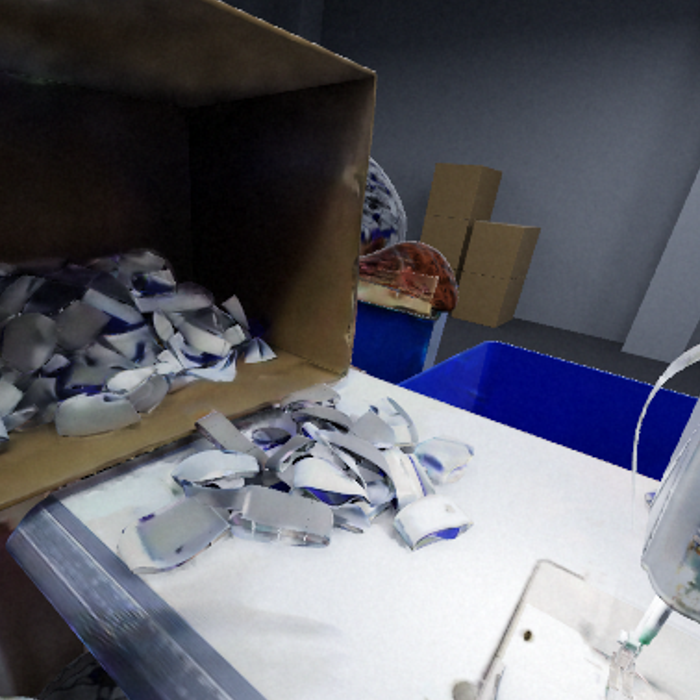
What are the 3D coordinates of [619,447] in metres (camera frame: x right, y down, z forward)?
(0.577, 0.222, 1.051)

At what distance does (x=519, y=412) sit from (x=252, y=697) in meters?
1.022

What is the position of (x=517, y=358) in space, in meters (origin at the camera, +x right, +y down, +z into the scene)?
(0.390, 0.029, 1.148)

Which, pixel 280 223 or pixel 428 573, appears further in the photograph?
pixel 280 223

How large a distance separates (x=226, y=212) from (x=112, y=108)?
225 mm

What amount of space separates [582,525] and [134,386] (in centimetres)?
51.8

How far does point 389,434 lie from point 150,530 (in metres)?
0.293

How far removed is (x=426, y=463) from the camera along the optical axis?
512 millimetres

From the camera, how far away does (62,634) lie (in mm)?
742

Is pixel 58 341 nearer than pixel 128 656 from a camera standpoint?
No

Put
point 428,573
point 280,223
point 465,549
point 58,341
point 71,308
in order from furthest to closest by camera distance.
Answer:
point 280,223 > point 71,308 > point 58,341 > point 465,549 > point 428,573

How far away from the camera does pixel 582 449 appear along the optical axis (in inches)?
42.99

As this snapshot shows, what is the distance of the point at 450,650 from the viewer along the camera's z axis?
31.3 cm

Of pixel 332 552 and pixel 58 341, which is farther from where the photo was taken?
pixel 58 341

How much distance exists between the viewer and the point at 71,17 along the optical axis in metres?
0.421

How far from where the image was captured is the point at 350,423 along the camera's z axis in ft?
1.805

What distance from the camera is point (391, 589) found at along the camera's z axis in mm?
356

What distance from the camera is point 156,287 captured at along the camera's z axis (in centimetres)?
67.7

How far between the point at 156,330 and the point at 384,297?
86.2 cm

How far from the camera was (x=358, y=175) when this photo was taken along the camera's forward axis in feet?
2.124

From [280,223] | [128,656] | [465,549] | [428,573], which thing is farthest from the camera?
[280,223]

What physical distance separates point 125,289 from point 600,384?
3.216ft

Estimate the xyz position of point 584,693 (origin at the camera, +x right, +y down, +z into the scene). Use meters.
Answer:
(0.156, 0.233, 0.301)
